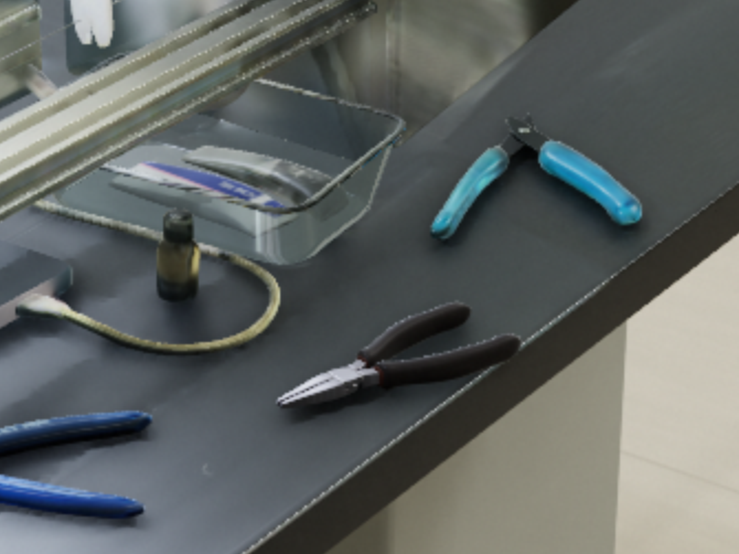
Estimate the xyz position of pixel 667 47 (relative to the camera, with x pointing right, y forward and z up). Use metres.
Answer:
(0.167, 1.707, 0.128)

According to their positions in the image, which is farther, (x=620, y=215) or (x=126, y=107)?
(x=620, y=215)

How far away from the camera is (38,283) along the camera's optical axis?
4.690 ft

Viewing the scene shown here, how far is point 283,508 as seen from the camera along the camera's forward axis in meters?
1.279

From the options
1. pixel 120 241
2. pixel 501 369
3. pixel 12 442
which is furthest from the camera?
pixel 120 241

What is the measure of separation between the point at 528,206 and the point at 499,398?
159 millimetres

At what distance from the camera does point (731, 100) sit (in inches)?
64.74

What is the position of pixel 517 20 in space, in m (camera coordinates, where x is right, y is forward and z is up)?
(0.081, 1.678, 0.141)

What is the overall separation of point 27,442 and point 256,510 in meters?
0.109

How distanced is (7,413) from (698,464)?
1.703 metres

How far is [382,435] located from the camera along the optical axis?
52.42 inches

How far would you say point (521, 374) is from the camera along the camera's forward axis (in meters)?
1.413

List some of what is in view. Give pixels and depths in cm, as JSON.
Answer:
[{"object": "black handled pliers", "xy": [464, 360], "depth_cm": 136.9}, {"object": "light blue handled cutters", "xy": [557, 157], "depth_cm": 155.6}]

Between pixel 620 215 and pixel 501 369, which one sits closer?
pixel 501 369

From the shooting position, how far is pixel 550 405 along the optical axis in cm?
205.0

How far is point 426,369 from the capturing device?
136.3cm

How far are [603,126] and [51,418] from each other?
1.324 feet

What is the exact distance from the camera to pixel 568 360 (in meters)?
1.449
